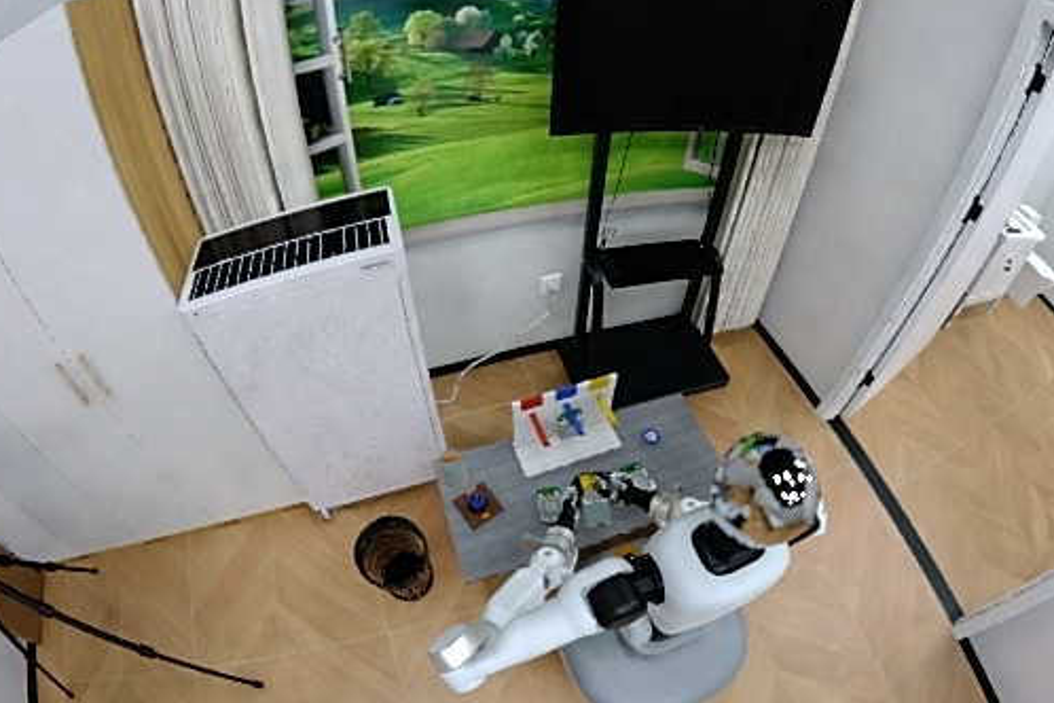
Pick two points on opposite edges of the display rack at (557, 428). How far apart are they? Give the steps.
Real size ≈ 33.9 cm
Edges: (514, 441), (613, 413)
Size in the image = sqrt((613 - 514)^2 + (441 - 413)^2) = 103 px
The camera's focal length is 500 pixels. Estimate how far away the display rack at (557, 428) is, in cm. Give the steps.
Distance from the camera = focal length * real size / size in the image = 500 * 33.9 / 103 = 164.6 cm
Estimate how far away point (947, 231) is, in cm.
133.4
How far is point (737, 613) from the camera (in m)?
1.377
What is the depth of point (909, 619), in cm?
159.4
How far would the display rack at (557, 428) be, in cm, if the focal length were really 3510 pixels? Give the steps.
Distance from the camera = focal length * real size / size in the image = 3510 * 33.9 / 103 = 1155.2 cm
